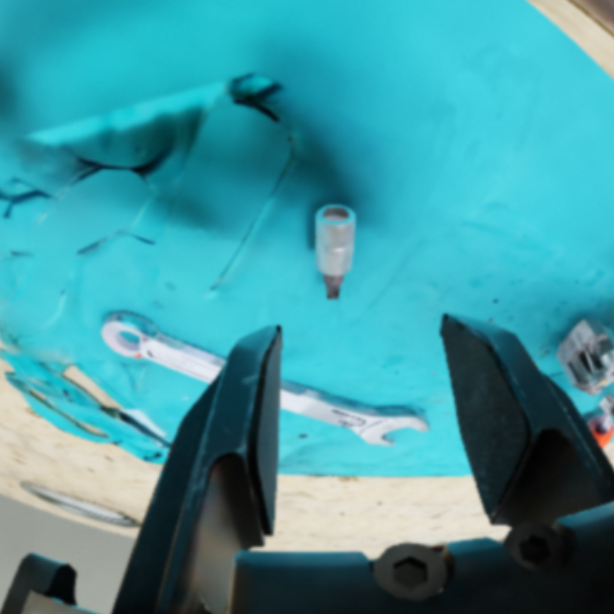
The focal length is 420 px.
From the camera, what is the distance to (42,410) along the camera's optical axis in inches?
9.20

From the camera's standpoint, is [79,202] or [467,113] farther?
[79,202]

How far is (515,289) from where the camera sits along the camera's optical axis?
0.499ft

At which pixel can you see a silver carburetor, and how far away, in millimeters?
(577, 354), 167 millimeters

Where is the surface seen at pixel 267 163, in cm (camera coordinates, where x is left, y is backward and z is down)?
(1.2, -11.6, -4.1)

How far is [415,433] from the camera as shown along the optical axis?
0.24m

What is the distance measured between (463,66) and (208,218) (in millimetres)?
90

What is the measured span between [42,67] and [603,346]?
9.48 inches

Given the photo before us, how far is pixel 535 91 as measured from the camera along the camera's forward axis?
0.10 metres

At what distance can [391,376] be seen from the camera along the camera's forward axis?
0.631ft

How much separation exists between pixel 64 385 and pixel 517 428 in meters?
0.23

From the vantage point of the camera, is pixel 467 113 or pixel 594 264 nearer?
pixel 467 113

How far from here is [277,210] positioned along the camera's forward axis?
5.01 inches

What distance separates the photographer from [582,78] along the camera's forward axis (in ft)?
0.30

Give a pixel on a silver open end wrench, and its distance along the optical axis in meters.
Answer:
(341, 415), 0.206 meters

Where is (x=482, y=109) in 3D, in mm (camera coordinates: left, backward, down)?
(-50, -101, -55)

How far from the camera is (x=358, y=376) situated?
192mm

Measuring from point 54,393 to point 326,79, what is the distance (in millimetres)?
228

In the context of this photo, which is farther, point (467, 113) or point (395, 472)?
point (395, 472)
